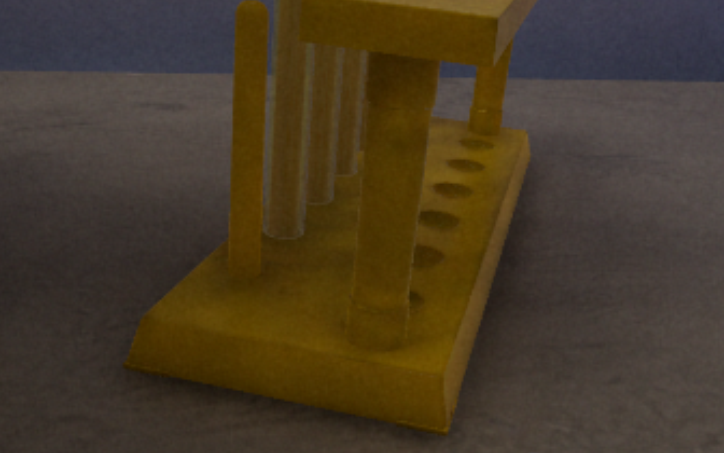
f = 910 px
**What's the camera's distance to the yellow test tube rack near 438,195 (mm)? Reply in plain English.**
The depth is 315 mm.

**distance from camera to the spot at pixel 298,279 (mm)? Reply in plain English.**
About 241 mm from the camera.

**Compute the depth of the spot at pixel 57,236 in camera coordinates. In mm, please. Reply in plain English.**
288 mm.

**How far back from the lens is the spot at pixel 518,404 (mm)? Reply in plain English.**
Approximately 217 mm.

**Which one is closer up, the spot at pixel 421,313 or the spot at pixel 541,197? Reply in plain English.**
It's the spot at pixel 421,313.

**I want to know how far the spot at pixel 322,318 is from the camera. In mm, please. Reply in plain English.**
Close to 221 mm.

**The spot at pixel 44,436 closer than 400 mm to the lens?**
yes

